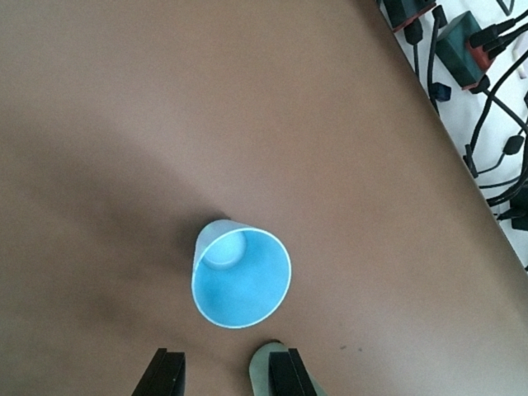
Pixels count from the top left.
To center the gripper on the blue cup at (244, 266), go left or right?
To reach the blue cup at (244, 266), the hand has to go right.
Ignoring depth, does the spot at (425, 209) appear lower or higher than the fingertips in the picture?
In the picture, the spot at (425, 209) appears higher than the fingertips.
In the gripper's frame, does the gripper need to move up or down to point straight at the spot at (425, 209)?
In the gripper's frame, pointing straight at the spot at (425, 209) requires the gripper to move up.
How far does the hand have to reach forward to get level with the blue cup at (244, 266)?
The forward offset of the blue cup at (244, 266) from the gripper's fingertips along the gripper's pointing direction is 0.106 m.
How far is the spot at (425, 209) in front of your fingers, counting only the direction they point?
In the gripper's forward direction, the gap from the tips to the spot at (425, 209) measures 0.200 m.
